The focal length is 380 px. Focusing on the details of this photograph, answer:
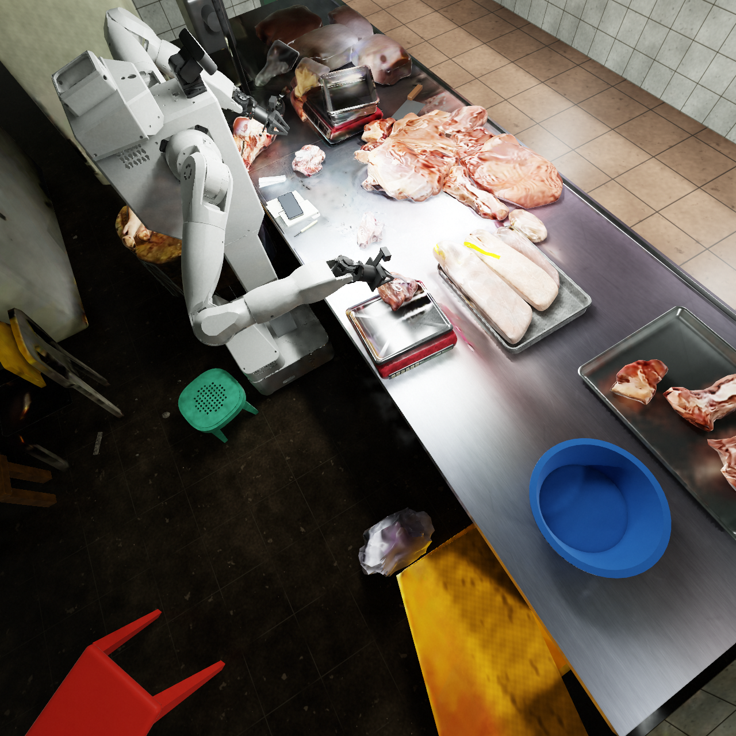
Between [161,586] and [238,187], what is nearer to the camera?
[238,187]

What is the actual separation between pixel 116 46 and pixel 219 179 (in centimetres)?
71.5

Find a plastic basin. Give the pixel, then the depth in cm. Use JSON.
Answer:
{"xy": [577, 516], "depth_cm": 115.5}

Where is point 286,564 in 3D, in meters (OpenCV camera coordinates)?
(-0.405, 0.971, 1.895)

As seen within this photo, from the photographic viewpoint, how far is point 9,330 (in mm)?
1704

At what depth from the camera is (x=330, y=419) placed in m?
2.194

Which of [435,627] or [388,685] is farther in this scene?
[388,685]

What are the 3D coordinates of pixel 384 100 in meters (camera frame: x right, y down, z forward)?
(0.093, -1.464, 2.100)

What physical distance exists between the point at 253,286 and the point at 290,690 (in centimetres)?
179.0

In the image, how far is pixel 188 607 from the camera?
1.850 m

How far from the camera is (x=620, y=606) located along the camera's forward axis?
105.6cm

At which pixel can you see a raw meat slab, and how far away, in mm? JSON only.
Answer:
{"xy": [493, 288], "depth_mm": 1402}

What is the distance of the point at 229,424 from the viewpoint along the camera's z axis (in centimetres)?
223.2

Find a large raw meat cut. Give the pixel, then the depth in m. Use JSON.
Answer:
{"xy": [406, 164], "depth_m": 1.690}

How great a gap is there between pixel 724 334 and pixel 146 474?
2725 millimetres

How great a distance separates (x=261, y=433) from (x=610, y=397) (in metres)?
1.711

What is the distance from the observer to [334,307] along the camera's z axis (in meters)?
1.553

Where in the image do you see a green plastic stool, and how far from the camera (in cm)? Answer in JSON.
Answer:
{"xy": [206, 379], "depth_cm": 208.3}

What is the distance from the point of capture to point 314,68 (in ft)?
6.612

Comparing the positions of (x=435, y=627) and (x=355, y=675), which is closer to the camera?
(x=435, y=627)

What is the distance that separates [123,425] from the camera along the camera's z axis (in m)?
2.284
